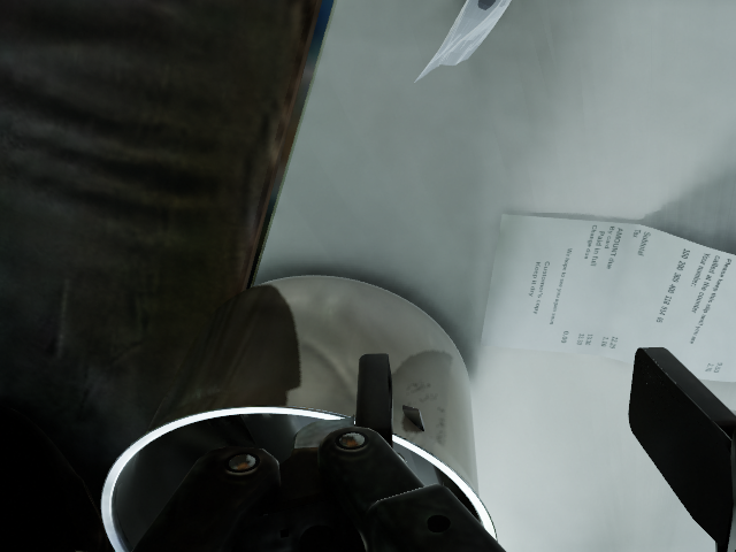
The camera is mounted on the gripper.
### Estimate the sideways and vertical offset of point (681, 77) from the gripper's line of sight. Answer in m.
Right 0.089 metres / up 0.067 metres

### Does point (353, 63) lie on the left-hand or right-hand side of the gripper?
Left

### Point (500, 500) closer than 0.6 metres to the fingertips? Write 1 for yes and 0 for no.
1

### To point my fingers straight at point (353, 63), up or down in my image?
Up

